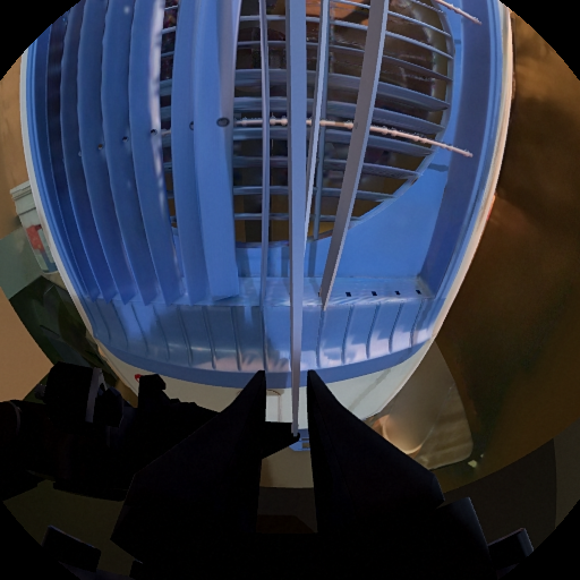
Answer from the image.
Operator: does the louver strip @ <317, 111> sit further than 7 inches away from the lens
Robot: No.
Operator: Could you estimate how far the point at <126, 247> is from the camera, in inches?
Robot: 7.2 inches.
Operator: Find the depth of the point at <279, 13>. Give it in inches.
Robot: 9.7 inches.
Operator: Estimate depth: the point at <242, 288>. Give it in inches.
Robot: 10.1 inches.
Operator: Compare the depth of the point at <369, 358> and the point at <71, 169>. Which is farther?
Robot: The point at <369, 358>.
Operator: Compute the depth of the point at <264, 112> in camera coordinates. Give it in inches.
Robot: 4.7 inches.
